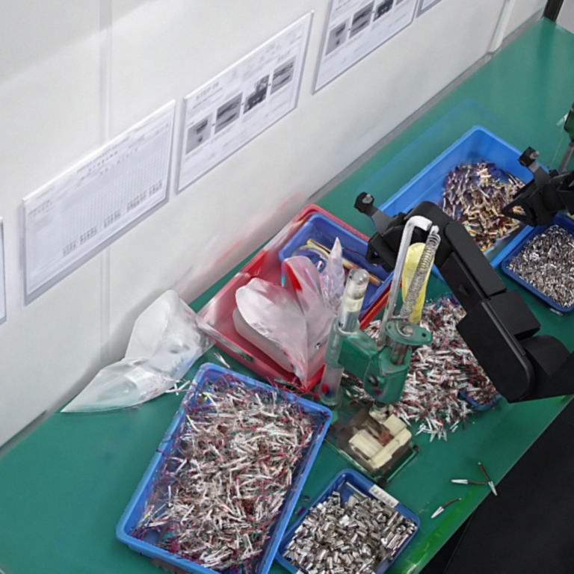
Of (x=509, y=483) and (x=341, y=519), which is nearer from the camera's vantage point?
(x=341, y=519)

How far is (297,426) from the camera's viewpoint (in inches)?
81.10

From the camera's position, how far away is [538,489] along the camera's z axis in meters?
2.71

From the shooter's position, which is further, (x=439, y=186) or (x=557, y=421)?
(x=557, y=421)

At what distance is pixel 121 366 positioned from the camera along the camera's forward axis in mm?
2100

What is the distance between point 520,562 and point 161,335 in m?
1.00

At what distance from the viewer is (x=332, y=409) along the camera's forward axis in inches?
83.47

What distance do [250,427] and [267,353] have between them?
0.607ft

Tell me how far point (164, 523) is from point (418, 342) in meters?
0.50

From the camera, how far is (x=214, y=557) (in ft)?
6.29

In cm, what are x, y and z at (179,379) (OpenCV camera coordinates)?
(-19.0, 16.3, 214.0)

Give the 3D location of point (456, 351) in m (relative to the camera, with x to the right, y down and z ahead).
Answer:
(0.308, 0.118, 2.207)

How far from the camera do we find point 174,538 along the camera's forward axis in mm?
1923

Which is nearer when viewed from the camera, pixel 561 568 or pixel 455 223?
pixel 455 223

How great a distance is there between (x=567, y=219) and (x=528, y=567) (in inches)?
29.41

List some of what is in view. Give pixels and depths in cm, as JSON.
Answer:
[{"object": "green bench press machine", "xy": [369, 440], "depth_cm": 207.8}, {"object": "small blue tray", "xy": [330, 488], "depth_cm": 203.6}]

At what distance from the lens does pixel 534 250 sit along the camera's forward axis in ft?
8.03

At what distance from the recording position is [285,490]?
1.99 metres
